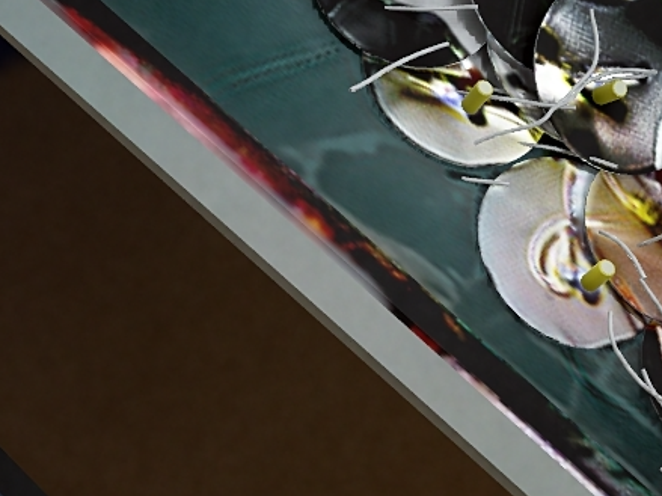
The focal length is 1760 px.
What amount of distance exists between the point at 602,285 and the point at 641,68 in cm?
9.1

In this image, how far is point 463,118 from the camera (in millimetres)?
664

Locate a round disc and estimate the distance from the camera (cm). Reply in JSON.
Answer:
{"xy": [522, 234], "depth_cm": 65.0}

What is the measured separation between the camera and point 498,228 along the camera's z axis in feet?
2.124

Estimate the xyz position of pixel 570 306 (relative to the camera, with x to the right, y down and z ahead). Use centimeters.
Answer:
(8.8, 2.2, 64.4)

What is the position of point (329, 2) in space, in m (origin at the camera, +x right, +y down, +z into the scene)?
(-0.001, -0.092, 0.662)

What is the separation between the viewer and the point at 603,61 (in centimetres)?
67.8

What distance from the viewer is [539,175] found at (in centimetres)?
66.5

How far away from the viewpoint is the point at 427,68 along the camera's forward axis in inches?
26.15

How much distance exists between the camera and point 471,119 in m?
0.665

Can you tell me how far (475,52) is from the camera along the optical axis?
675mm

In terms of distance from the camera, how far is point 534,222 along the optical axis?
655 millimetres

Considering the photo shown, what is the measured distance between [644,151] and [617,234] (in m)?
0.039

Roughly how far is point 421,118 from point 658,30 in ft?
0.347
